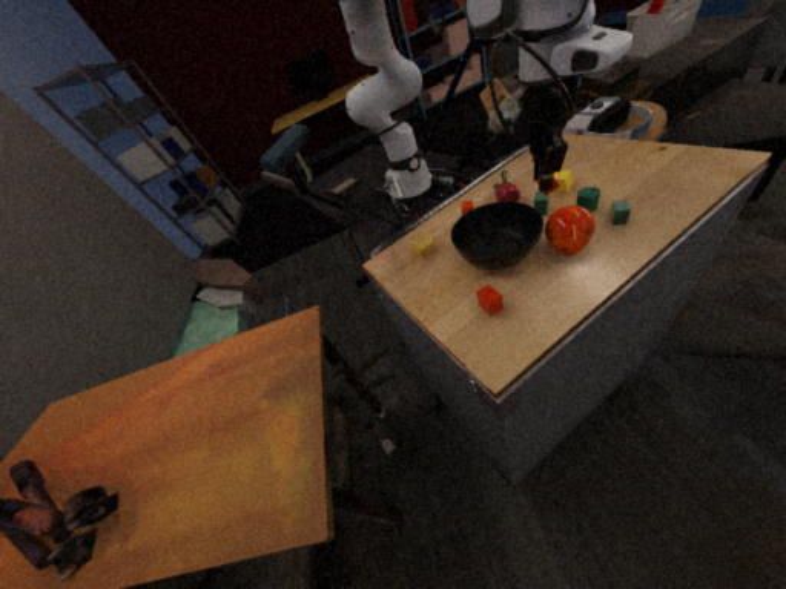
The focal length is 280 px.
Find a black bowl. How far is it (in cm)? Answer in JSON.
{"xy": [501, 240], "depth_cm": 60.7}
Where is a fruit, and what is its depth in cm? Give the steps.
Location: (568, 227)
Opposite edges: (554, 213), (586, 245)
Apparent size = sqrt((586 - 554)^2 + (245 - 213)^2) = 45 px
Physical size: about 7.8 cm
Distance from the camera = focal length * physical size / apparent size = 280 * 7.8 / 45 = 48.5 cm
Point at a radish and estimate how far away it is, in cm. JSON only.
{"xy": [515, 194], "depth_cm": 64.6}
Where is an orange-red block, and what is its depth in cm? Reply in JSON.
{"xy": [495, 306], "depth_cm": 48.0}
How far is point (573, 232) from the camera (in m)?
0.484
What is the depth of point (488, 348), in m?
0.456
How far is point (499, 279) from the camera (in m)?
0.543
